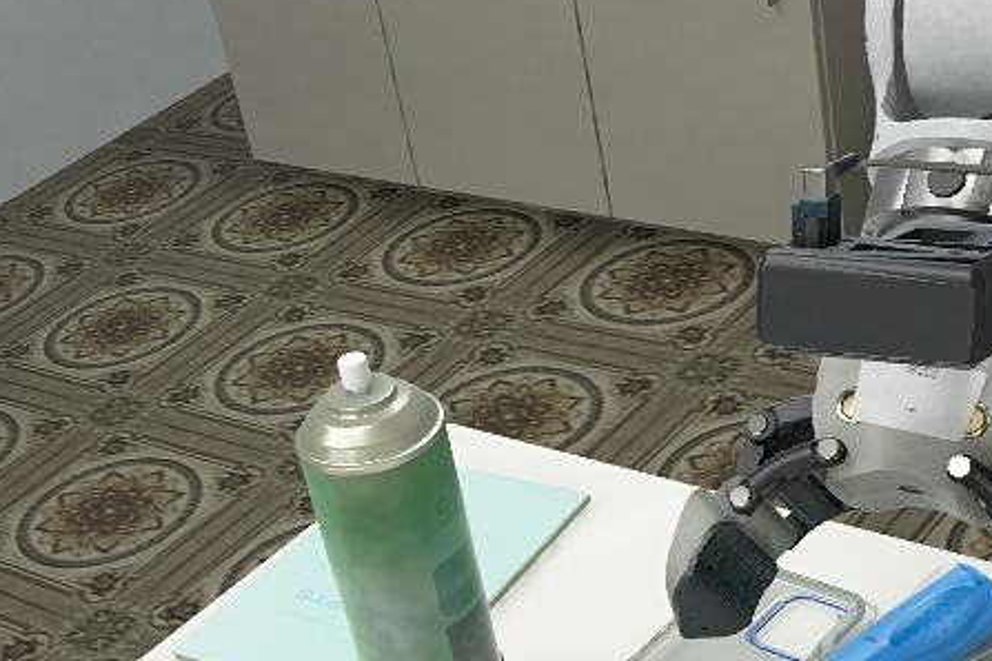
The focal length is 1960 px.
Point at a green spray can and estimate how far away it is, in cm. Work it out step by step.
Pixel: (380, 524)
Opposite edges: (346, 623), (483, 589)
Size in pixels = √((483 - 346)² + (623 - 589)²) = 141 px
Physical size ≈ 6.2 cm
Distance from the camera = focal length × physical size / size in pixels = 1960 × 6.2 / 141 = 86.2 cm
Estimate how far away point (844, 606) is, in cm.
99.0
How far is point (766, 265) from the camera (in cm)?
56.1
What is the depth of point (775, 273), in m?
0.560
